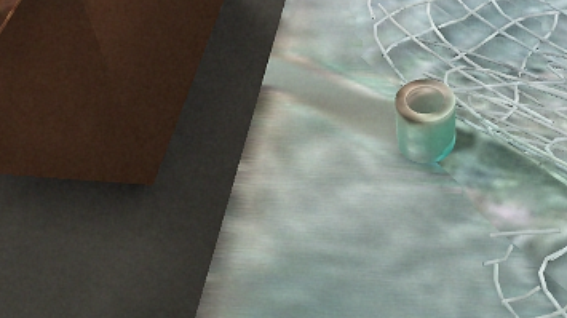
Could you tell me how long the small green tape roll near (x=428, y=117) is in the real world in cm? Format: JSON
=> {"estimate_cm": 7.4}
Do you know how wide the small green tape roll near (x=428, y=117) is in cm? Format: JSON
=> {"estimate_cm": 5.0}
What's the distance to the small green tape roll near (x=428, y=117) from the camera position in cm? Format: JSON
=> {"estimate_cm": 70.9}
